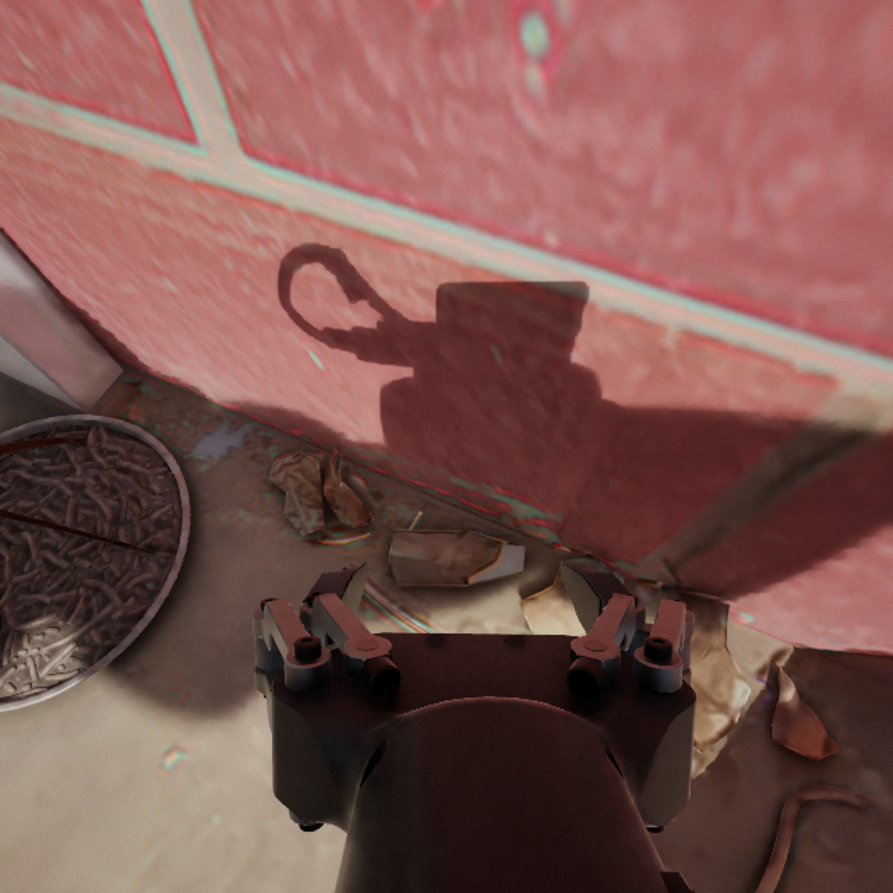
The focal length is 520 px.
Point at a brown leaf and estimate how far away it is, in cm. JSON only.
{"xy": [307, 501], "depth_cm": 29.9}
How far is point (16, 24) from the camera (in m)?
0.143
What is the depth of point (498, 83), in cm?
10.4
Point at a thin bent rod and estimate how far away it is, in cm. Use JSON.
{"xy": [787, 832], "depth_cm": 22.9}
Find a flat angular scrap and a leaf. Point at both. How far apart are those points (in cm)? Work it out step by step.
Flat angular scrap: pixel (431, 557), depth ≈ 28.4 cm
Leaf: pixel (787, 713), depth ≈ 24.9 cm
Gap across the image ≈ 18.2 cm
Depth gap = 28.4 - 24.9 = 3.5 cm
Total distance = sqrt(gap across the image^2 + depth gap^2) = sqrt(18.2^2 + 3.5^2) = 18.5 cm
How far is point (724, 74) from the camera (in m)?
0.088
